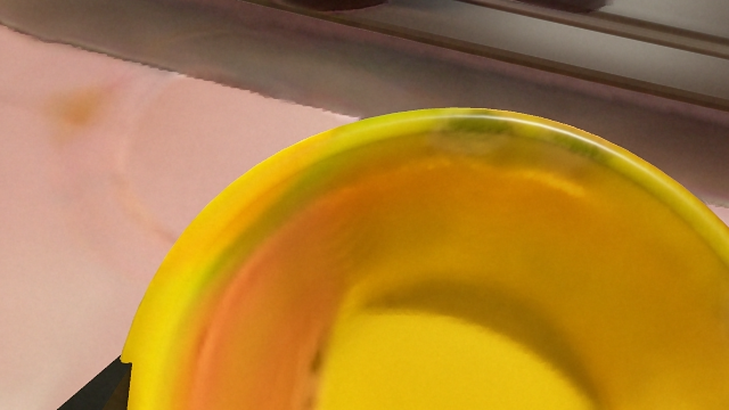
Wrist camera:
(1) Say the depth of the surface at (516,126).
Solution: The distance between the lens and the surface at (516,126) is 9.2 centimeters.
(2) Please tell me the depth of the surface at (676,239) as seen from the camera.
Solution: The range from the camera to the surface at (676,239) is 9.0 centimeters.
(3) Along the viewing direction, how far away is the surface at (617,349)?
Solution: The distance from the camera to the surface at (617,349) comes out to 9.9 centimeters.
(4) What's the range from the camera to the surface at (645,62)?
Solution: In camera coordinates, the surface at (645,62) has a depth of 21.5 centimeters.
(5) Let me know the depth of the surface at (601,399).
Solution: Along the camera's viewing axis, the surface at (601,399) is 10.1 centimeters out.
